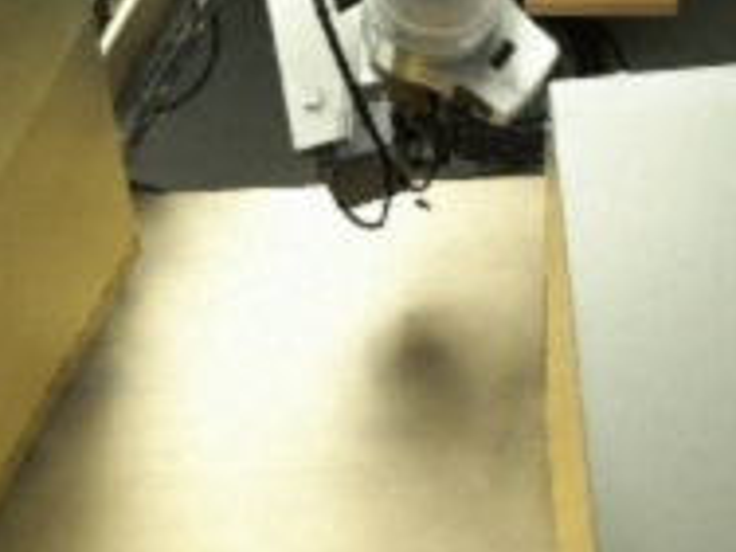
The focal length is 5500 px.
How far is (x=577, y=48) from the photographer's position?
5.00m

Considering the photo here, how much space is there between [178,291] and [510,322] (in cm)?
24.3

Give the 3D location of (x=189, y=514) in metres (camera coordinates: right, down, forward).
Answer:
(-0.128, 0.172, 3.948)

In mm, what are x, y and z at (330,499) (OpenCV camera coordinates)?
(-27, 160, 3949)

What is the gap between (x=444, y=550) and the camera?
393.6 centimetres

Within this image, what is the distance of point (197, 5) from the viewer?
3.88 m

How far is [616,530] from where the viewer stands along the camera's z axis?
3231 mm

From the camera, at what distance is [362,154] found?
12.404 feet

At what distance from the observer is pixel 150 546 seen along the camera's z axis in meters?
3.94

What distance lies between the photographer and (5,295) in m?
3.67

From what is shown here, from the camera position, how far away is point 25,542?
3.94 m

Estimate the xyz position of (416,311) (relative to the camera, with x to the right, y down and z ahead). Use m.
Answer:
(0.036, 0.026, 3.991)

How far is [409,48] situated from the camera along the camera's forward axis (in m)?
3.57
